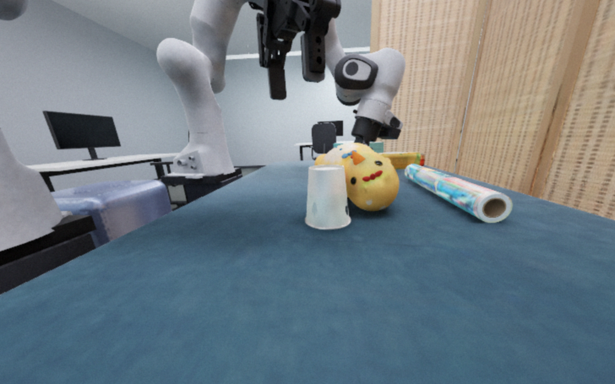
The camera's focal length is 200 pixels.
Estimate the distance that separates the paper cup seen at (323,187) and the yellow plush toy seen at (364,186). 7.1cm
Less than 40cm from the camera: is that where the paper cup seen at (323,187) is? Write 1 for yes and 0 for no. 1
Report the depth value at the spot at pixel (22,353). 13.4cm
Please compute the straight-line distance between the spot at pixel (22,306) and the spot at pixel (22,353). 6.9cm
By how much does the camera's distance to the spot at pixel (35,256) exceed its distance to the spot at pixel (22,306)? 8.7cm
